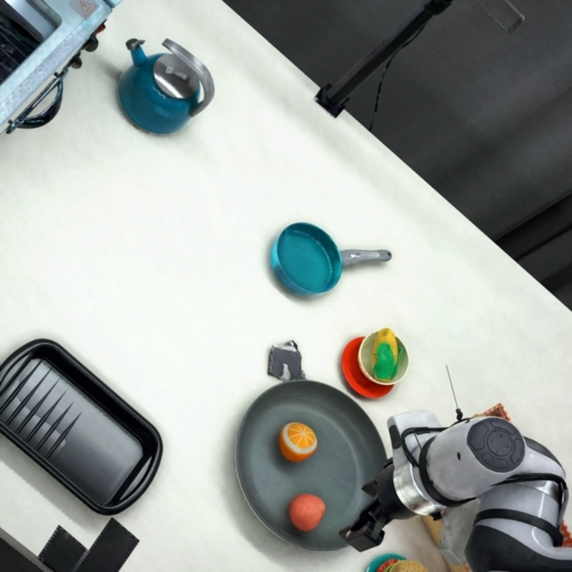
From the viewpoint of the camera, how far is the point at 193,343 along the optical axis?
2336 mm

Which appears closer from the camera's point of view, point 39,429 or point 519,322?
point 39,429

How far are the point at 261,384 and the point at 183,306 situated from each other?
0.16 metres

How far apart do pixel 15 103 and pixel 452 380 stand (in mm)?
841

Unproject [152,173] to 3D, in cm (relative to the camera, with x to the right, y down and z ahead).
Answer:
(-19.6, -16.5, 240.0)

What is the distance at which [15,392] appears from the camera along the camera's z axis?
2.17 meters

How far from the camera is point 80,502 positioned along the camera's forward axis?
7.114 ft

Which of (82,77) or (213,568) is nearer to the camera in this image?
(213,568)

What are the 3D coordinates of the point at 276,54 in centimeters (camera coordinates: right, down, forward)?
(-1.4, -36.6, 259.0)

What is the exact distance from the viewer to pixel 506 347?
2614mm

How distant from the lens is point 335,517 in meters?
2.34

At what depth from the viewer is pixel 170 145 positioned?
7.979ft

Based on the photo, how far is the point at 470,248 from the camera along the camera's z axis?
2.65m

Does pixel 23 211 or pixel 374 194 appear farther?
pixel 374 194

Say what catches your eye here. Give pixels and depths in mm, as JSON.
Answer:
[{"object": "red toy fruit", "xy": [306, 508], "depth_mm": 2274}, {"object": "toy corn", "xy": [385, 366], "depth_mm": 2427}, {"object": "black grill tray", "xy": [68, 417], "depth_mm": 2199}, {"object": "blue kettle", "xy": [153, 112], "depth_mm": 2385}, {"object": "orange", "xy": [300, 435], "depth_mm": 2313}, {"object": "small blue pan", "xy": [311, 267], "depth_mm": 2478}]

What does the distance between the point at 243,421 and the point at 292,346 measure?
0.555ft

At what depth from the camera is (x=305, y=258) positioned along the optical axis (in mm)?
2479

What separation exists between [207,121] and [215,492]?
1.884ft
